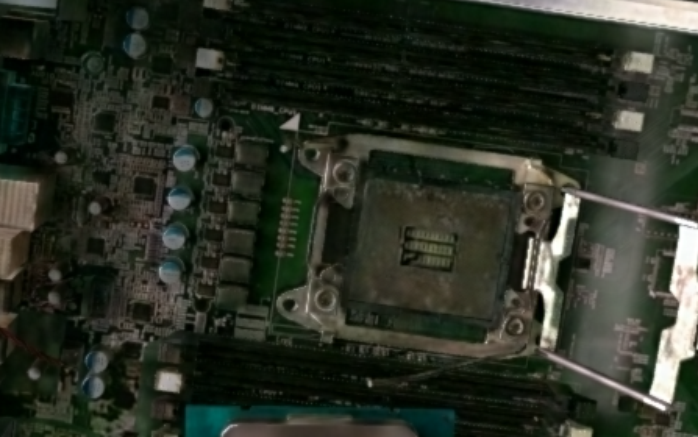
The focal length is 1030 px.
- how far away is the spot at pixel (477, 206) from the camera in this shot
(1) 37.5 centimeters (2) 99.4 centimeters (3) 61.1 centimeters
- 1
- how far away is the spot at pixel (459, 425) from the camera in this shot
(1) 11.9 centimeters (2) 70.9 centimeters (3) 21.6 centimeters (4) 39.2 centimeters
- 4
- how far away is the spot at pixel (620, 28) from the camera in this shot
(1) 37.1 centimeters (2) 20.8 centimeters (3) 11.6 centimeters
- 1
- how far away is the spot at pixel (508, 53) from the camera in this shot
(1) 37.0 centimeters (2) 23.1 centimeters
- 1
